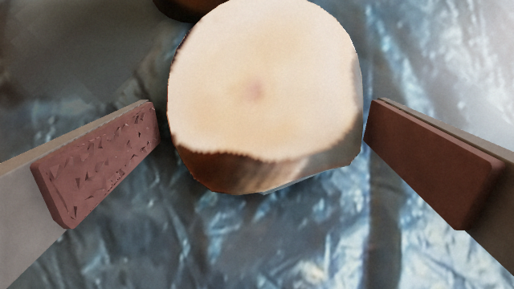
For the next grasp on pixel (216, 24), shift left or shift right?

left

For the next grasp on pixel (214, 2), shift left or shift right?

left

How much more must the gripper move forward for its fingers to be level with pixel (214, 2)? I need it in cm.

3.5 centimeters

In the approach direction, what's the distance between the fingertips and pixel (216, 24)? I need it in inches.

0.7 inches

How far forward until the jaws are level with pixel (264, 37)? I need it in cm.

1.4 centimeters

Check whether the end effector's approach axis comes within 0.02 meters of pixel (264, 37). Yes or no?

no

